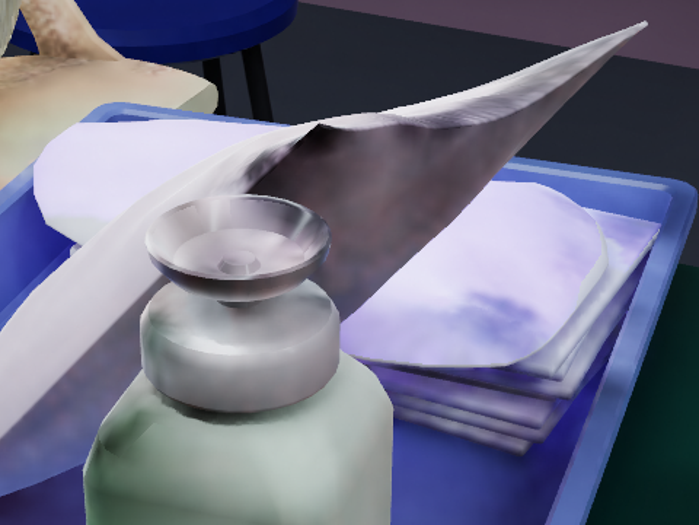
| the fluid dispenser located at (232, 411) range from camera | 33 centimetres. |
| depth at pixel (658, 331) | 59 centimetres. |
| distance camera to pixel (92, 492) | 34 centimetres. |
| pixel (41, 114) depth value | 72 centimetres. |
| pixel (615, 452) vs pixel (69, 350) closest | Pixel (69, 350). |
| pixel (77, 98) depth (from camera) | 73 centimetres. |
